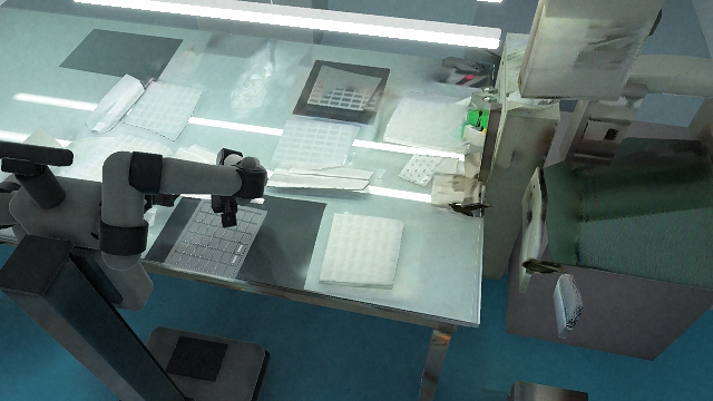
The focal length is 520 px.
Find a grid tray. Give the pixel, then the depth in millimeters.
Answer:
[201, 254], 1623 millimeters

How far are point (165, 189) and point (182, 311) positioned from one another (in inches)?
55.03

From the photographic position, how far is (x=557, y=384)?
2.115 metres

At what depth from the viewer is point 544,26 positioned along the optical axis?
1.392 m

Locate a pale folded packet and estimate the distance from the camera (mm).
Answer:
(123, 103), 2073 mm

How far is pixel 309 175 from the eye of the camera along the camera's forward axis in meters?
1.808

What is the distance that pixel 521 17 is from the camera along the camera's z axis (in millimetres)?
2432

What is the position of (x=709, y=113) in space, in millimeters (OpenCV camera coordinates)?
(1266, -314, 1882)

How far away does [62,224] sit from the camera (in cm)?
110.2

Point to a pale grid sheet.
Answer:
(322, 150)

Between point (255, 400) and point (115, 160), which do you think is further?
point (255, 400)

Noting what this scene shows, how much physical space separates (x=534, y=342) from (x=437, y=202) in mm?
918

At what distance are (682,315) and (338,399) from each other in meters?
1.316

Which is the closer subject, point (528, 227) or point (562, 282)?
point (562, 282)

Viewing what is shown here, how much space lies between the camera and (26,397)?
211.9 cm

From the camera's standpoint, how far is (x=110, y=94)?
2109mm

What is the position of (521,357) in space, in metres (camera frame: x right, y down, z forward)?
(0.691, 0.654, 2.191)

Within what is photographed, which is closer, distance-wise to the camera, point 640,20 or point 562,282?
point 640,20

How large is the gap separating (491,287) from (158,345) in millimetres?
1445

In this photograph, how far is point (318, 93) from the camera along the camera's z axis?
6.890ft
